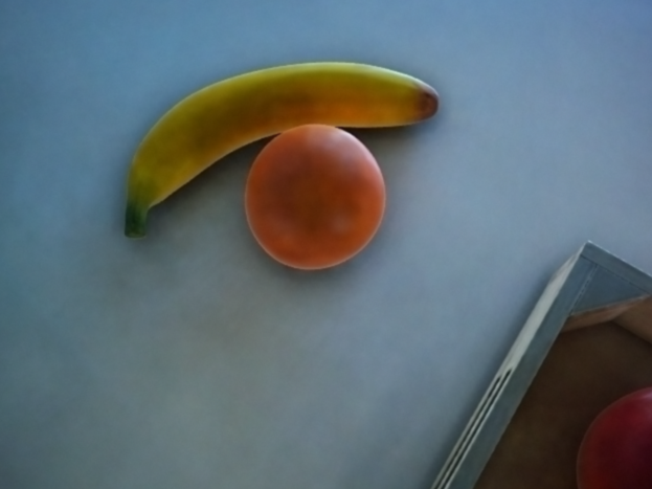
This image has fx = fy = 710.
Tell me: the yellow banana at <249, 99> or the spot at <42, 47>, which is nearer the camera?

The yellow banana at <249, 99> is nearer.

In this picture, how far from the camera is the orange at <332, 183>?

Its depth is about 32.2 centimeters.

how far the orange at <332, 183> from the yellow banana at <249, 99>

About 8.2 centimeters apart.

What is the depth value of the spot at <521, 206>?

Looks like 39.4 centimeters.

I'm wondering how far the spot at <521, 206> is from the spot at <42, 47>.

30.3 centimeters or so.

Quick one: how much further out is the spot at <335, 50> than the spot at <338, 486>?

8.2 centimeters.

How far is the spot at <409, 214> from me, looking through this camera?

I'd estimate 39.4 centimeters.

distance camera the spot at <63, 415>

Roughly 36.1 centimeters.

